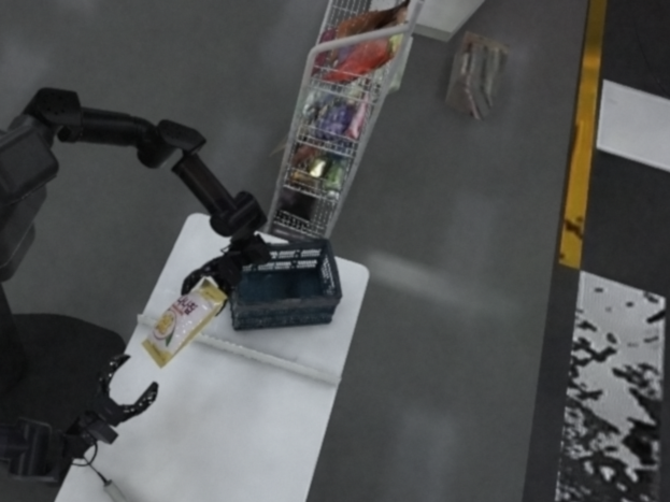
Length of the yellow snack bag seen at x=180, y=327?
Answer: 23cm
Depth-wise, which is further back, the yellow snack bag seen at x=180, y=327 or the divider bar seen at x=331, y=379?
Answer: The divider bar
